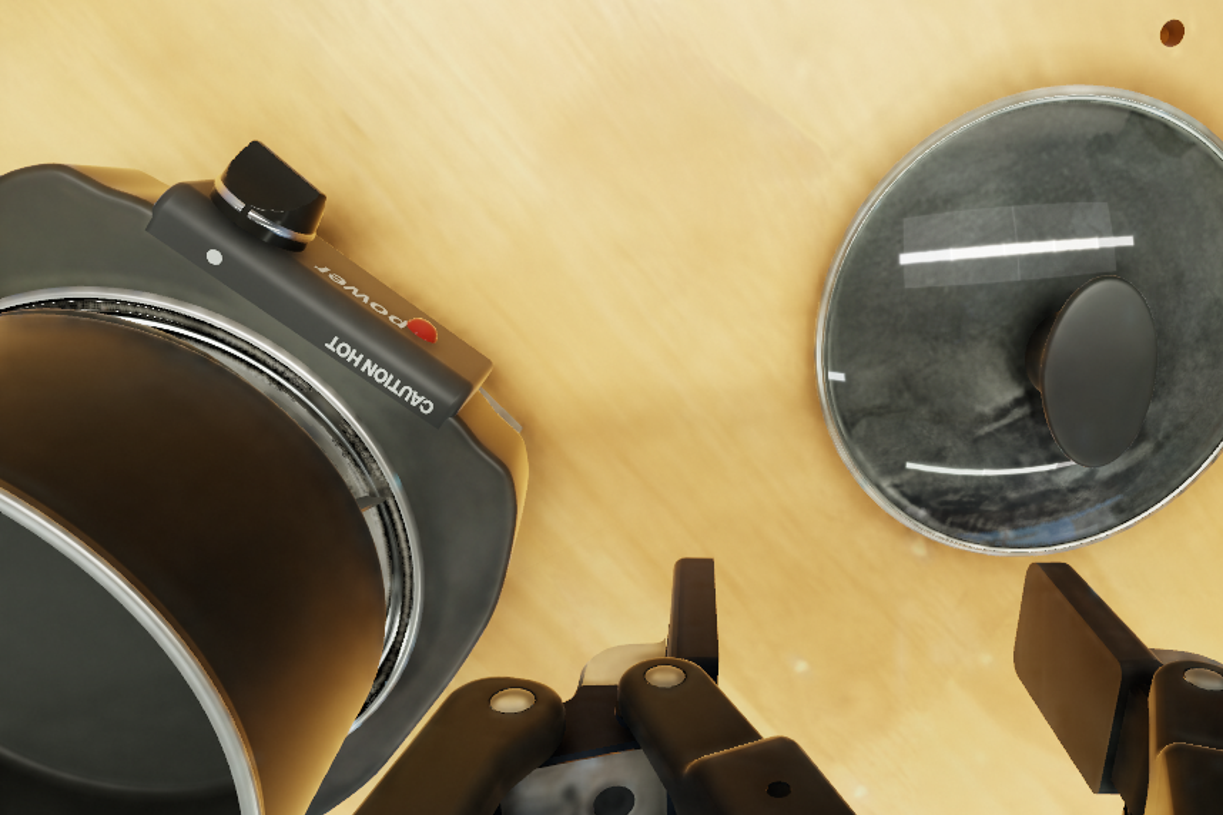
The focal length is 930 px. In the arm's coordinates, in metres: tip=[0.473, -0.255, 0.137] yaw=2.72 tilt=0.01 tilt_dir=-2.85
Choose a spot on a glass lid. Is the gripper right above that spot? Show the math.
Glass lid: pixel (1069, 241)
Going straight down, the gripper lands at: (772, 362)
Offset right in the picture ~ 0.094 m
Offset up in the picture ~ 0.049 m
Picture right, in the arm's axes = (cos(yaw), sin(yaw)) = (cos(2.72), sin(2.72)) = (-0.912, 0.409)
Picture up, in the arm's axes = (-sin(yaw), cos(yaw)) = (-0.409, -0.912)
Move = offset right * picture right + offset up * picture up = 0.094 * (-0.912, 0.409) + 0.049 * (-0.409, -0.912) = (-0.106, -0.006) m
Goal = tip + move = (0.473, -0.255) + (-0.106, -0.006) = (0.367, -0.261) m
Length of the move = sqrt((-0.106)**2 + (-0.006)**2) = 0.106 m
Lined up (within 0.02 m)? 0.106 >= 0.02, so no
